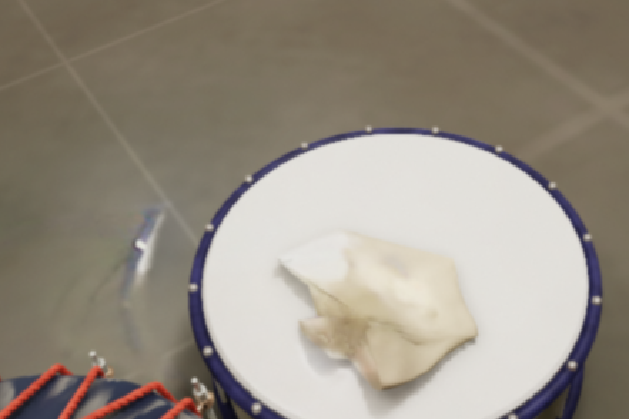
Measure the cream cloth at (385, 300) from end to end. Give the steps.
Actual size ≈ 16.0 cm
Endpoints: (302, 330), (457, 275)
Apparent size = √((457 − 302)² + (330 − 275)²) = 164 px
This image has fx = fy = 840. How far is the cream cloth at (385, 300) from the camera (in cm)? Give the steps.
Distance = focal length × actual size / apparent size = 840 × 16.0 / 164 = 82.0 cm
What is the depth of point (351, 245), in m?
0.821
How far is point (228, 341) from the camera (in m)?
0.779
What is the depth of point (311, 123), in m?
1.215
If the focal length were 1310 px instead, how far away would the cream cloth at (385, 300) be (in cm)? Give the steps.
Distance = focal length × actual size / apparent size = 1310 × 16.0 / 164 = 127.8 cm
